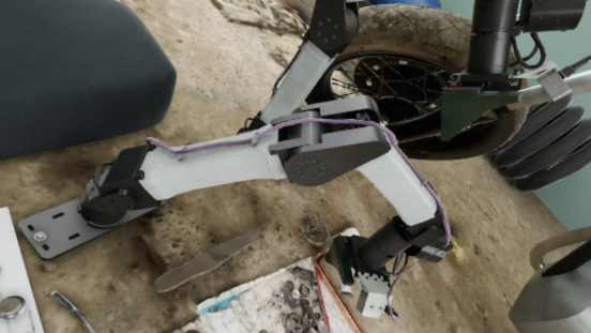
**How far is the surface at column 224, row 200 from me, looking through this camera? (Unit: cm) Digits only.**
68.8

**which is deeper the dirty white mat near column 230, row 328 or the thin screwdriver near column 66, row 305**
dirty white mat

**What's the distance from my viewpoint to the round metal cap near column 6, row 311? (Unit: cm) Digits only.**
39.1

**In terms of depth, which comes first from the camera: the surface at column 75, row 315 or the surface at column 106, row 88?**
surface at column 75, row 315

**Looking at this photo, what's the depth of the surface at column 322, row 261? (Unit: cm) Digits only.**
72.2

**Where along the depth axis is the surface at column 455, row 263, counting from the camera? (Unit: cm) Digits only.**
107.1

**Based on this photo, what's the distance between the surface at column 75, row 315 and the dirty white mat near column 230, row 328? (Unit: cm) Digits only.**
22.3

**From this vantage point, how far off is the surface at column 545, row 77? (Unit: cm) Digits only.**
42.6

